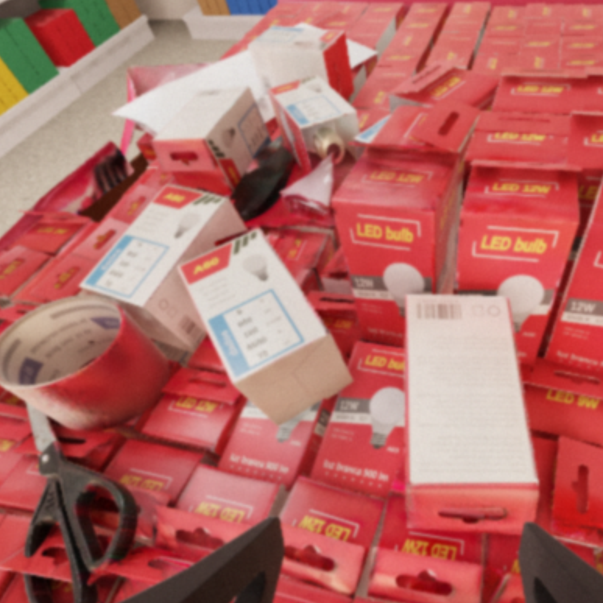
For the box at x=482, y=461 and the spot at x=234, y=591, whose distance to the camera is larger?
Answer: The box at x=482, y=461
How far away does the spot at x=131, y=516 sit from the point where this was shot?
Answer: About 0.216 metres
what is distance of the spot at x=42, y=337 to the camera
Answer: About 0.333 metres
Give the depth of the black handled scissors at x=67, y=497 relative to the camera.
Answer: About 0.243 metres
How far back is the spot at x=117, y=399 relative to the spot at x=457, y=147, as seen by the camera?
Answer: About 0.042 metres
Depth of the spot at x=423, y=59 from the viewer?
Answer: About 0.660 metres
